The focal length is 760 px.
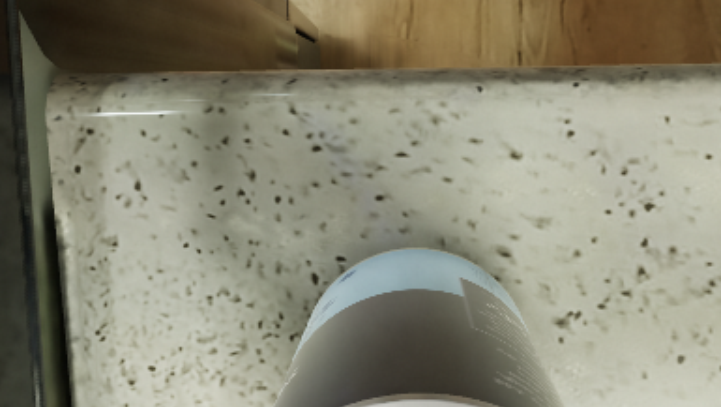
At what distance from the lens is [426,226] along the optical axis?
0.908ft

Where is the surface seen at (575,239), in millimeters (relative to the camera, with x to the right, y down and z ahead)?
(79, 13, 274)

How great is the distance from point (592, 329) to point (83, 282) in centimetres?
19.0

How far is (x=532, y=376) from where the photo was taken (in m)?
0.180

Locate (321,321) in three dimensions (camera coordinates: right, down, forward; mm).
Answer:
(-11, 36, 232)

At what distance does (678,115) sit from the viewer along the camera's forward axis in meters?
0.264

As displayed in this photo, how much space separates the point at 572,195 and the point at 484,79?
5.3 cm

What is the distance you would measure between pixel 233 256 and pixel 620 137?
0.483ft

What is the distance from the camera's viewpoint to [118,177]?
11.09 inches

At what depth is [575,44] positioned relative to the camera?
1100 mm

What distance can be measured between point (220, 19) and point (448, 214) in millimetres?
321

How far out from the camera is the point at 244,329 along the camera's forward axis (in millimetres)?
287

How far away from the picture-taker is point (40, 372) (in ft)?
0.900

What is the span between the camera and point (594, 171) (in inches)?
10.61

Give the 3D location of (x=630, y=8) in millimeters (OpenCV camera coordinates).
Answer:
(396, -285, 1087)

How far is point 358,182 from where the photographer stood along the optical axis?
0.276 m
